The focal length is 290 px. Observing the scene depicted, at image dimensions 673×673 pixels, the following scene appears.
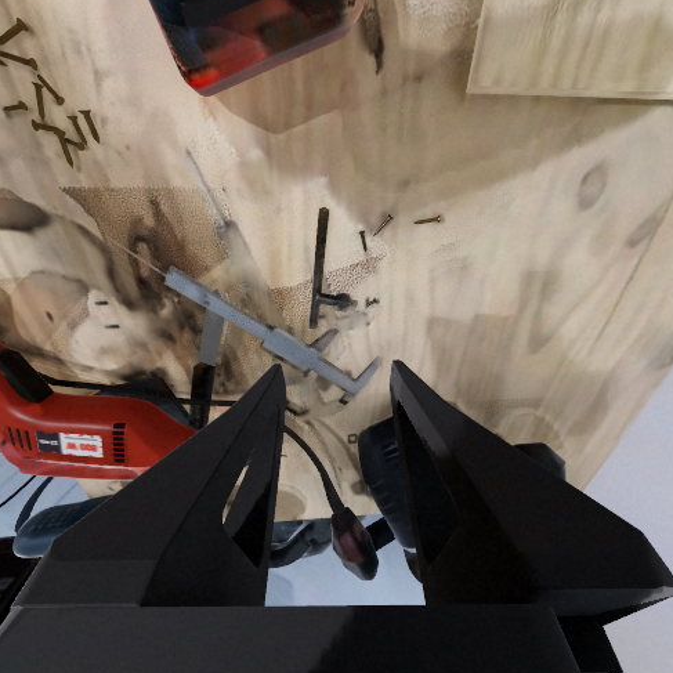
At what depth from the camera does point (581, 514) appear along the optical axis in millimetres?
41

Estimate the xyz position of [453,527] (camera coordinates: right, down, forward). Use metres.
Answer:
(0.034, 0.058, 0.080)

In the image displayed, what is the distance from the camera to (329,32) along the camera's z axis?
0.174 meters

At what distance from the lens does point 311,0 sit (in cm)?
16.1

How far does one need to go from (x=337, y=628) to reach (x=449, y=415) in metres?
0.049

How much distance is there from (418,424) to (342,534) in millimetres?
319

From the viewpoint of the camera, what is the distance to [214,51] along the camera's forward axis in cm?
16.3

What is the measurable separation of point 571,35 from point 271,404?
0.303 meters

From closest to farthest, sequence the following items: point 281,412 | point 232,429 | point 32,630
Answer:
point 32,630, point 232,429, point 281,412

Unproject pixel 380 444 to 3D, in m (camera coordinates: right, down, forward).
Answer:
(0.052, 0.137, 0.335)

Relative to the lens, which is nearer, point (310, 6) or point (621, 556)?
point (621, 556)

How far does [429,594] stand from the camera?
0.074 m

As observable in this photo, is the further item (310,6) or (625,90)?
(625,90)

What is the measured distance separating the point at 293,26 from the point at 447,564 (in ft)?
0.777

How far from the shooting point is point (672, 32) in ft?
0.713

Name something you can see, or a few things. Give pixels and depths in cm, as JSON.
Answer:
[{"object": "chuck key", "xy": [319, 299], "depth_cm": 28.3}, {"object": "red corded drill", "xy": [58, 438], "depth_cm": 26.7}, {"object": "black power cord", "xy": [172, 400], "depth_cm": 30.4}, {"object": "metal caliper", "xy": [176, 279], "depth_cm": 26.2}]

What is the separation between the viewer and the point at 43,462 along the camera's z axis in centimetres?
27.8

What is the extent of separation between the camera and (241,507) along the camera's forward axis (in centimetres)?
8.4
